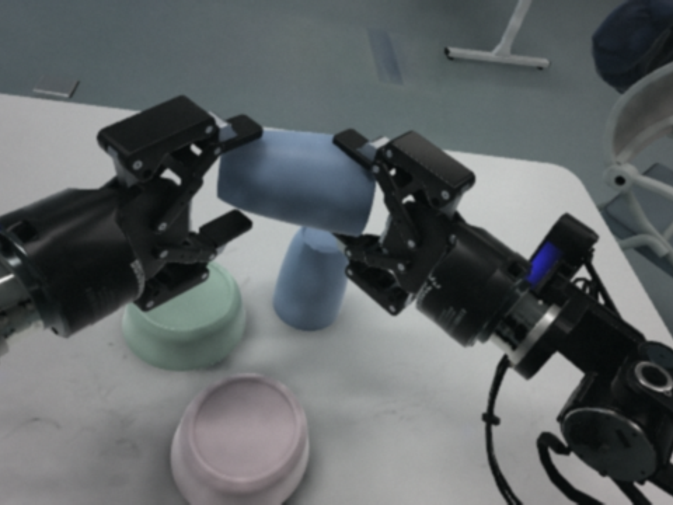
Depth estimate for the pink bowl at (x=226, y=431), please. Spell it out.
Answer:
four hundred eleven millimetres
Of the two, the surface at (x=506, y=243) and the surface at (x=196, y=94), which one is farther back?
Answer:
the surface at (x=196, y=94)
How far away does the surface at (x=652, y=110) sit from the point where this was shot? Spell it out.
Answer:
one thousand four hundred nineteen millimetres
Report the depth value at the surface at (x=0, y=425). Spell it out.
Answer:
four hundred twenty-eight millimetres
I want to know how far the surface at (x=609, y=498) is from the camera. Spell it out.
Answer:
four hundred eighty millimetres
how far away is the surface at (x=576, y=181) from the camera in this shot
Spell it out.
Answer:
eight hundred forty-nine millimetres
